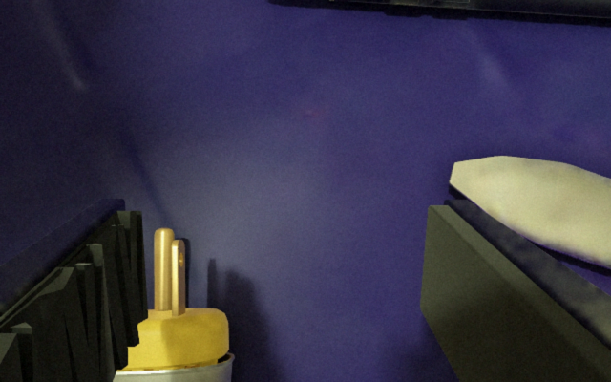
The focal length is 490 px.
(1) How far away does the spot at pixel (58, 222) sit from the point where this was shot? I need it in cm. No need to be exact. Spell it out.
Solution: Thirteen centimetres
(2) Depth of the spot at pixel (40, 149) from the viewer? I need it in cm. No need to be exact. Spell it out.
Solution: Fourteen centimetres
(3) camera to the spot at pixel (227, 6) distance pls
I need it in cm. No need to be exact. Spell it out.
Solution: Fifteen centimetres
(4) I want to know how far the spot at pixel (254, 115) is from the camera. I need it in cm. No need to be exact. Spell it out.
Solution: Fourteen centimetres
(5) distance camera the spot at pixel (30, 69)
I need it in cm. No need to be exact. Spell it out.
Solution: Fourteen centimetres
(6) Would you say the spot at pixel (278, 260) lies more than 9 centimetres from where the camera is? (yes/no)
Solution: Yes
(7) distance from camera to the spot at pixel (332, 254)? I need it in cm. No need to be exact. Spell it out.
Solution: Thirteen centimetres
